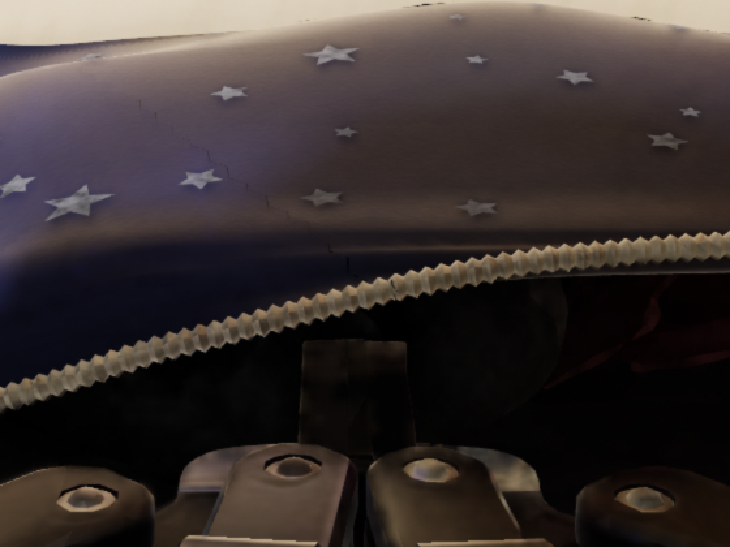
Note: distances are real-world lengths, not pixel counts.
Any idea how far the spot at pixel x=163, y=168 is from the spot at pixel x=707, y=469?
Answer:
10.5 centimetres
Along the viewing direction, how far away is the spot at pixel x=628, y=176?
Answer:
18.0 centimetres
Estimate how far from the lens the spot at pixel x=163, y=168 is.
Answer:
18.1 centimetres
I'd like the distance from the camera to the spot at pixel x=705, y=245.
Answer:
15.2 centimetres
Let me know the depth of the spot at pixel x=707, y=469.
Answer:
23.3 centimetres
